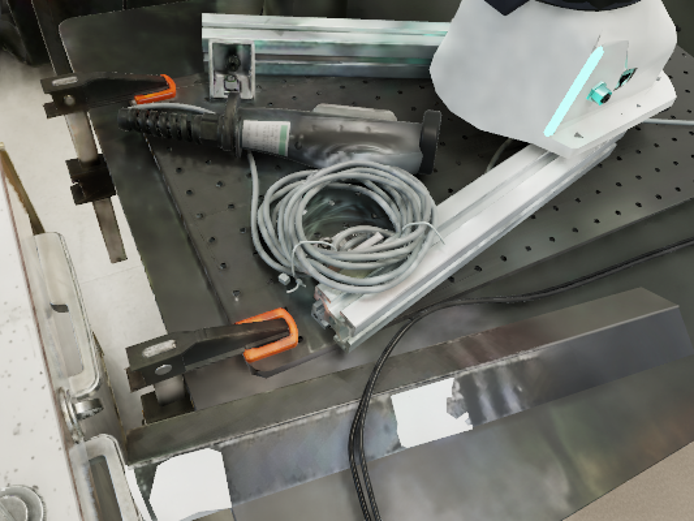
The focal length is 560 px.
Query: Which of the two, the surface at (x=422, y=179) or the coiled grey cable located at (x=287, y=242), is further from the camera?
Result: surface at (x=422, y=179)
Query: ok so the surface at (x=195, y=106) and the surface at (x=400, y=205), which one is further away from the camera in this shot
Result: surface at (x=195, y=106)
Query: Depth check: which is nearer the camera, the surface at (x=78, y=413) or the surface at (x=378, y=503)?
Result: surface at (x=378, y=503)
